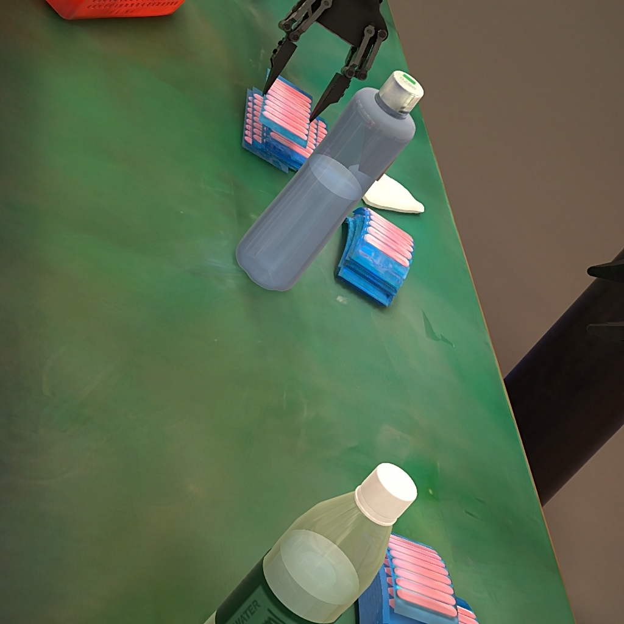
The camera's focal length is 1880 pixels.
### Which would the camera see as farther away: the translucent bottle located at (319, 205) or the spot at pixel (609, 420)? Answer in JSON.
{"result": "spot at pixel (609, 420)"}

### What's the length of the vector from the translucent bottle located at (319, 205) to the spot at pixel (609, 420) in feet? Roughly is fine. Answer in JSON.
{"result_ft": 2}

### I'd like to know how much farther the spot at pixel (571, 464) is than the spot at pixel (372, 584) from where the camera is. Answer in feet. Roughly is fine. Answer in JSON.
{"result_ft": 2}

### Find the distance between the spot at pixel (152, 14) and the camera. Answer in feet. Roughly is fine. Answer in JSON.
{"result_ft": 6}

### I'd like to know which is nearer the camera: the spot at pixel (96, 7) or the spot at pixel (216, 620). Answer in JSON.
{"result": "spot at pixel (216, 620)"}

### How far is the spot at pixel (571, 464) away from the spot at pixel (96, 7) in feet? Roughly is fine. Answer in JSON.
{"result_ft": 2}

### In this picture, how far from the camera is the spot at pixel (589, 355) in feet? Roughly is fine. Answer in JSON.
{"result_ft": 6}

